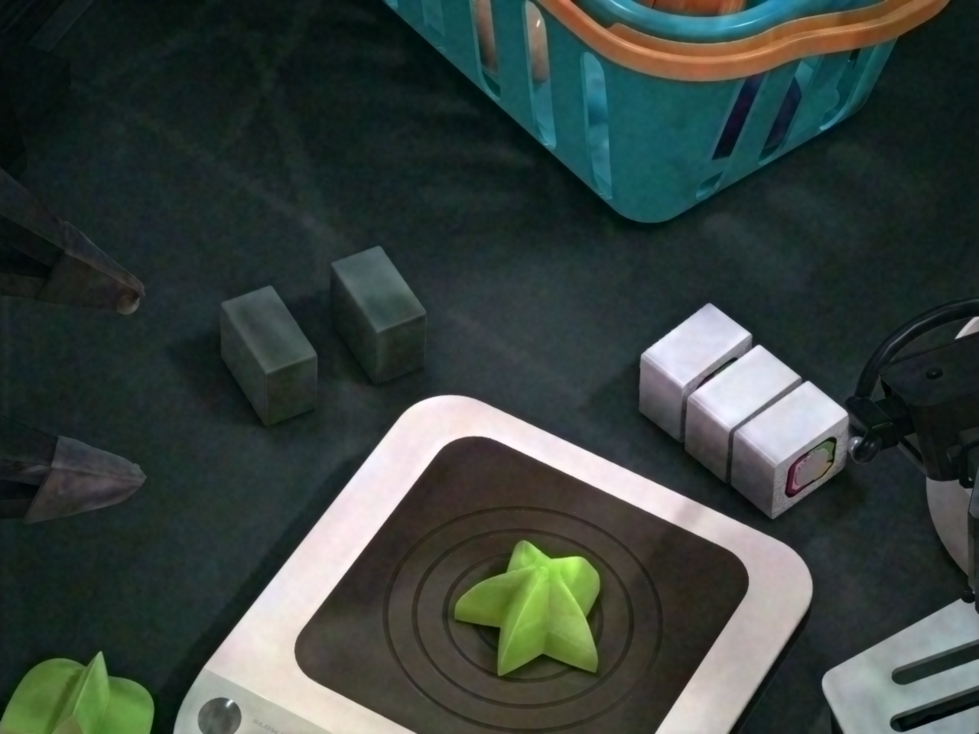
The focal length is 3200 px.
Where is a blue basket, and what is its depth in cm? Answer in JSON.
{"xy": [625, 128], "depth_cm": 112.9}
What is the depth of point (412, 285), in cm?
115.7
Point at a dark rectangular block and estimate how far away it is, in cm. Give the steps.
Position in the image: (378, 339)
Endpoints: (340, 259), (414, 369)
Apparent size = sqrt((414 - 340)^2 + (369 - 259)^2) = 133 px
Physical size: about 4.7 cm
Distance = focal length * physical size / apparent size = 3200 * 4.7 / 133 = 113.1 cm
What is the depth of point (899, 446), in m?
0.966
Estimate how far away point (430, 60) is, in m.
1.234
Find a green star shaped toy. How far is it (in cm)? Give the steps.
Position in the image: (551, 612)
Endpoints: (455, 608), (591, 608)
Apparent size = 591 - 455 = 136 px
Physical size: about 4.3 cm
Distance = focal length * physical size / apparent size = 3200 * 4.3 / 136 = 101.2 cm
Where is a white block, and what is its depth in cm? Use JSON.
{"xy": [812, 451], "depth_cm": 108.2}
